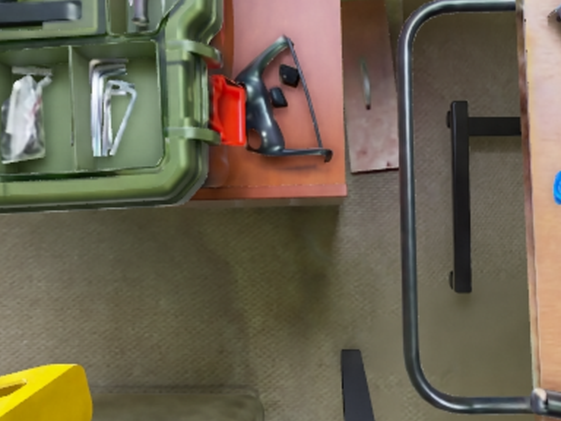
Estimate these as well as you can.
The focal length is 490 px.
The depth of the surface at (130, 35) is 0.356 m.
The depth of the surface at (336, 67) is 0.529 m.
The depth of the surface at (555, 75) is 0.373 m.
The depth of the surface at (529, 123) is 0.376 m.
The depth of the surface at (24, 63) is 0.386 m.
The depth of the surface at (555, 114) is 0.373 m.
